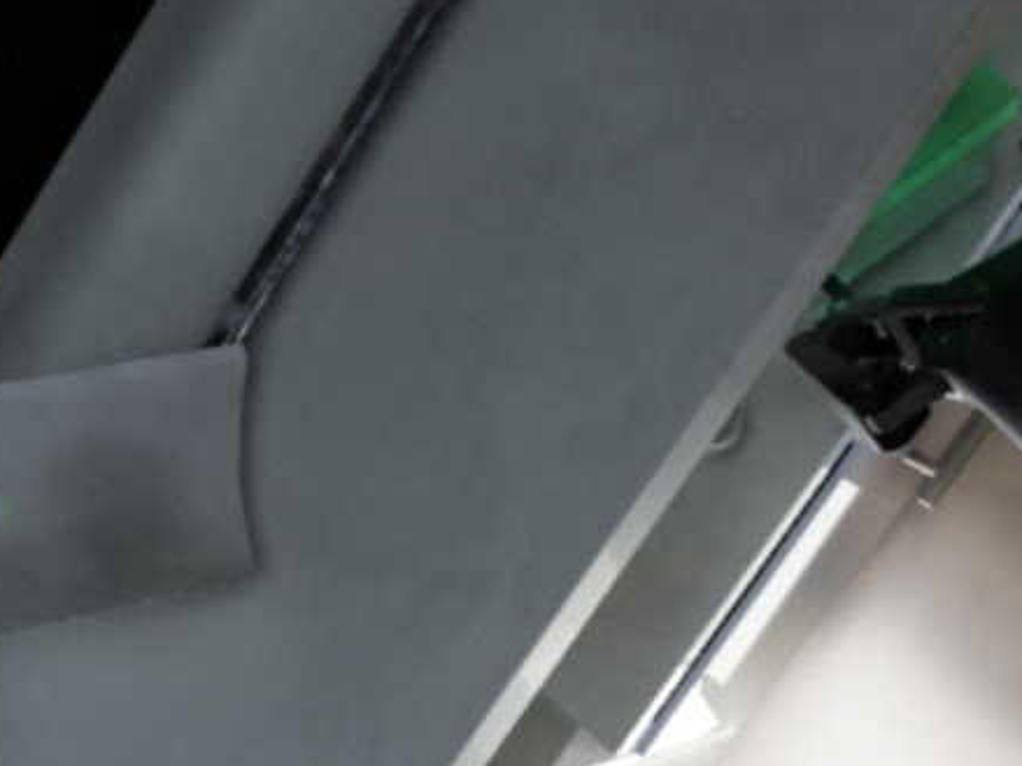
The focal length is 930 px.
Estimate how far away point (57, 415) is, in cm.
36.4
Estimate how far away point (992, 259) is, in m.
0.34
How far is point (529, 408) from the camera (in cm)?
28.6
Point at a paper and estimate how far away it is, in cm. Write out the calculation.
Position in the image: (138, 522)
Endpoints: (37, 377), (79, 616)
Apparent size = √((79 - 37)² + (616 - 377)²) = 243 px
Actual size ≈ 9.5 cm
Distance = focal length · actual size / apparent size = 930 · 9.5 / 243 = 36.4 cm
